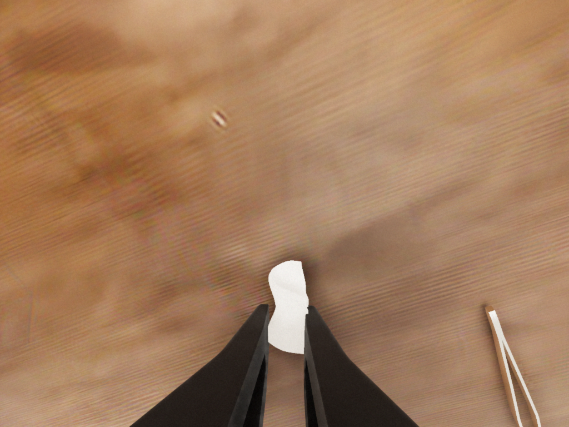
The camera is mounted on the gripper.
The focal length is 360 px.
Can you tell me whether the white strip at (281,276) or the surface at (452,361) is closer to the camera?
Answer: white strip at (281,276)
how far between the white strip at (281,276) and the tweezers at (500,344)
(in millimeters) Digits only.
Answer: 82
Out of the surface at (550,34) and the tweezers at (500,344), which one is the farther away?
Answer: tweezers at (500,344)
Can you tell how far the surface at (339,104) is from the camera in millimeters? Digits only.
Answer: 97
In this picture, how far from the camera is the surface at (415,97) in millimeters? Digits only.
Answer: 96
